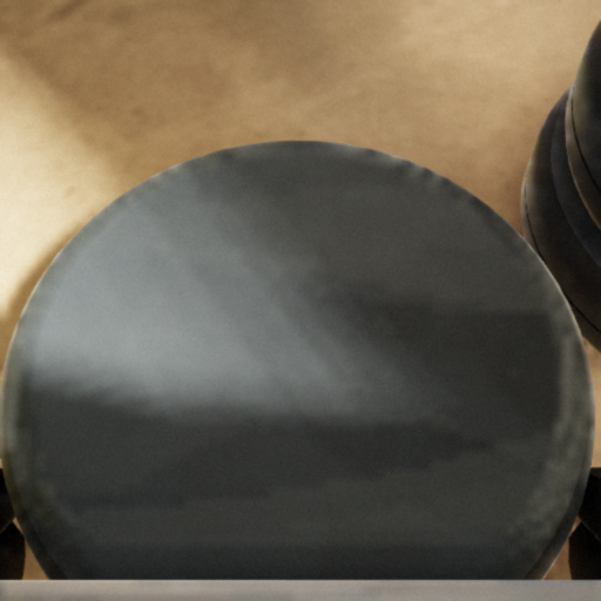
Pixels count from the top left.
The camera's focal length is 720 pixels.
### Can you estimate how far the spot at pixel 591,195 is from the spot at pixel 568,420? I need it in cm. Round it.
4 centimeters

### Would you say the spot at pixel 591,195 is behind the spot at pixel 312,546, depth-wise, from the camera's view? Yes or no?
yes

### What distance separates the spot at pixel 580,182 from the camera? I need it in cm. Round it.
11 centimeters

